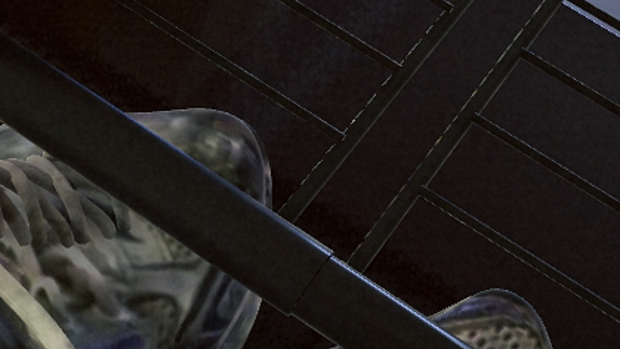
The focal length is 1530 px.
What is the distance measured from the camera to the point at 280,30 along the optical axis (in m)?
0.574

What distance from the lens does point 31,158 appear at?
408 millimetres

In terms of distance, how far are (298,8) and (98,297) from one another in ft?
0.292

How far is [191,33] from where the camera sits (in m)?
0.558

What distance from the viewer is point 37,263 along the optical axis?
1.206 ft

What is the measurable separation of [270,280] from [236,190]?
0.066ft

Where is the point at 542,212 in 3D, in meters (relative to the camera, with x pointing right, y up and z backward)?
(0.082, -0.013, -0.556)

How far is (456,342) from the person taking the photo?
304 mm

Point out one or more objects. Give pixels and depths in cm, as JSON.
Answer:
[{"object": "black metal shoe rack", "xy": [259, 259], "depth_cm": 30.4}]

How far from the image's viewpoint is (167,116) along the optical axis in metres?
0.446

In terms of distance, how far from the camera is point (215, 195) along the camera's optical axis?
307 millimetres

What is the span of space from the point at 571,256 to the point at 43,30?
20.0 centimetres

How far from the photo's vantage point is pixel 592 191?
35.2 cm

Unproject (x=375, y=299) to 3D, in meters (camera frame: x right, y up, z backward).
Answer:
(0.013, -0.024, -0.304)
